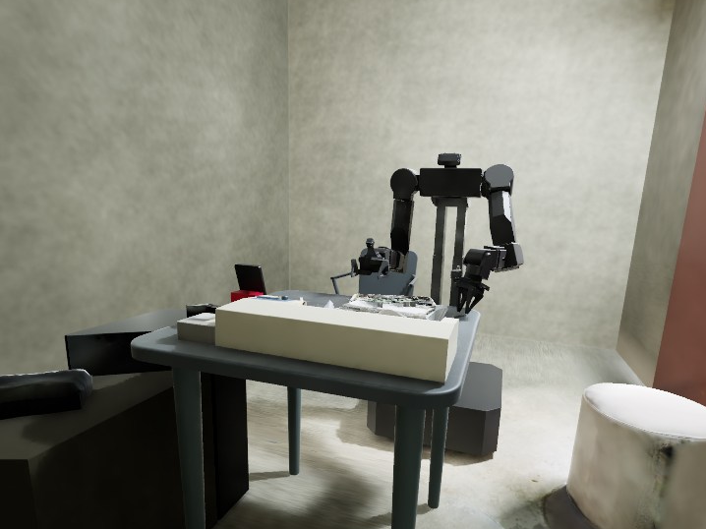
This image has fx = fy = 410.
Looking at this photo, is the white round pouffe near (657, 465) farther from the camera than the point at (252, 377)? (Y/N)

Y

How far from the camera would you say the point at (41, 226) is?

about 203.7 cm

In this picture, how far from the camera is the point at (133, 424)?

about 102.2 cm

